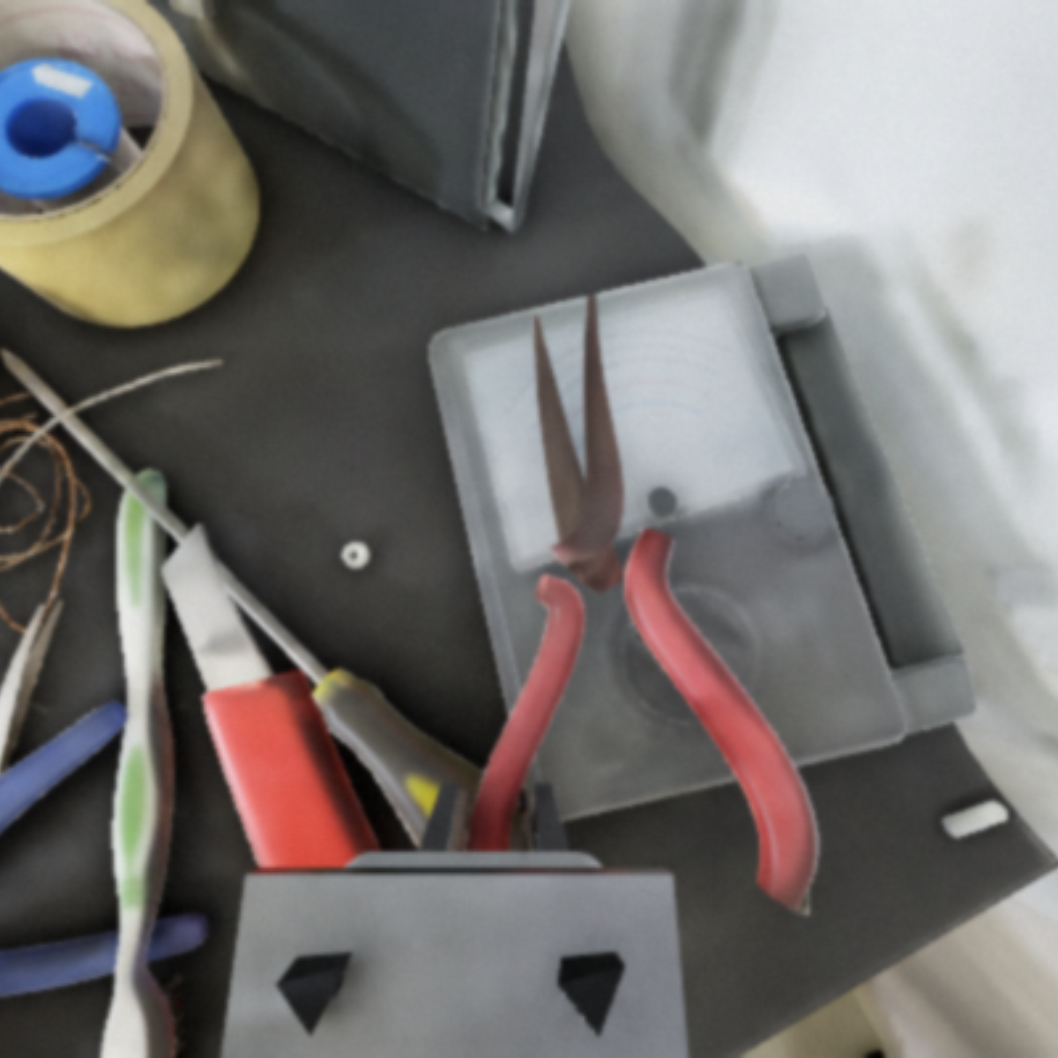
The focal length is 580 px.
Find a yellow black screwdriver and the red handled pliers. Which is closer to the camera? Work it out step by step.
Yellow black screwdriver: at (398, 741), depth ~ 18.1 cm
Red handled pliers: at (733, 733), depth ~ 12.7 cm
Depths: 12.7 < 18.1
Closer: red handled pliers
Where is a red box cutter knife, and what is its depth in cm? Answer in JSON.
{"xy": [276, 726], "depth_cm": 18.8}
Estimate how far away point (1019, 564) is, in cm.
21.3
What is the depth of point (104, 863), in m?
0.196
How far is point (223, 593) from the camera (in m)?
0.196
